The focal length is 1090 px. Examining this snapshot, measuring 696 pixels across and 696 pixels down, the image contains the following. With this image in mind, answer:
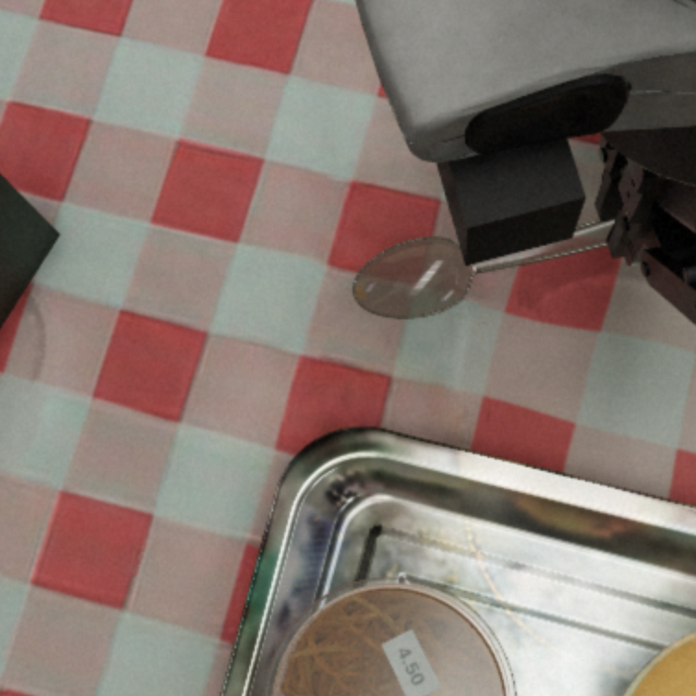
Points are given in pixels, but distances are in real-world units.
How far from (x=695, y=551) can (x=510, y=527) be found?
72 mm

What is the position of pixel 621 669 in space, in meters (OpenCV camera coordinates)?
(0.106, 0.125, 0.414)

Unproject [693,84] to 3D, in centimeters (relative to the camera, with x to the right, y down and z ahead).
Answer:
(6.4, -4.9, 19.9)

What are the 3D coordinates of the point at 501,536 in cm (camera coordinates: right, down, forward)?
(6.1, 7.5, 43.0)

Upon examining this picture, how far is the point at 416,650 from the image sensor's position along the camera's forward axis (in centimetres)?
35.9

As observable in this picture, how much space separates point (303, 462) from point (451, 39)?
0.831ft

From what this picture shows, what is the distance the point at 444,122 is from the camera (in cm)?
20.4

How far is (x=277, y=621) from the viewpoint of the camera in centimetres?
42.0

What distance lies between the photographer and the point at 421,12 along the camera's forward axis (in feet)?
0.676

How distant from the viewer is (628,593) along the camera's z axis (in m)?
0.420

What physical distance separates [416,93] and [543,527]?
26.0cm

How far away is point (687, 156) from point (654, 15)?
6.8 centimetres

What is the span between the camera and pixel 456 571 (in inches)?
16.83

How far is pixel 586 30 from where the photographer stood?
194 millimetres

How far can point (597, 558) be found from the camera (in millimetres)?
425

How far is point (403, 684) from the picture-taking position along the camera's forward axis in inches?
14.06
